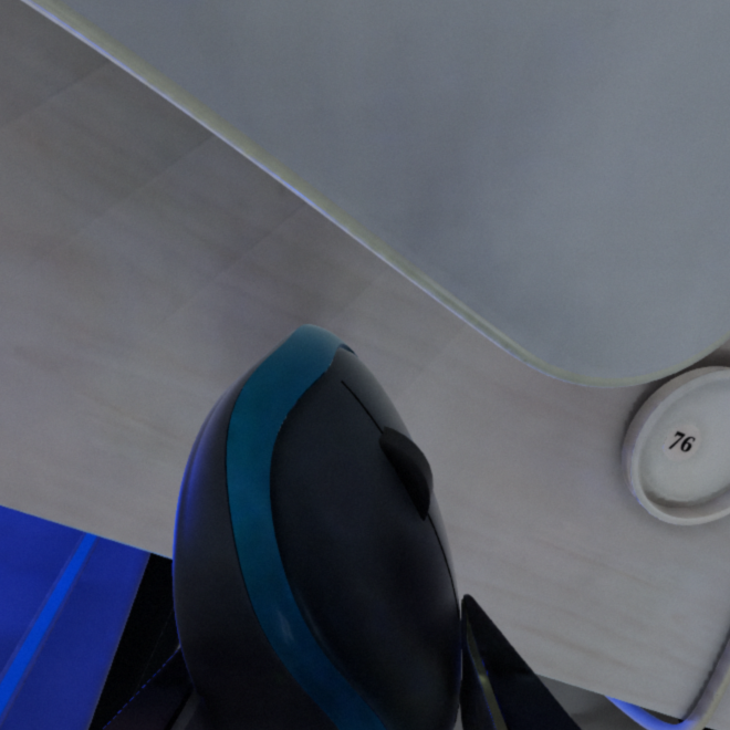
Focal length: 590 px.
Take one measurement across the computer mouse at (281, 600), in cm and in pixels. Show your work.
Physical size ≈ 4.2 cm
Edges: (176, 626), (452, 559)
Apparent size = √((452 - 176)² + (626 - 559)²) = 284 px
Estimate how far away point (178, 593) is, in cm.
7.2
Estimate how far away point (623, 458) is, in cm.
23.7
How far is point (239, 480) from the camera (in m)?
0.065
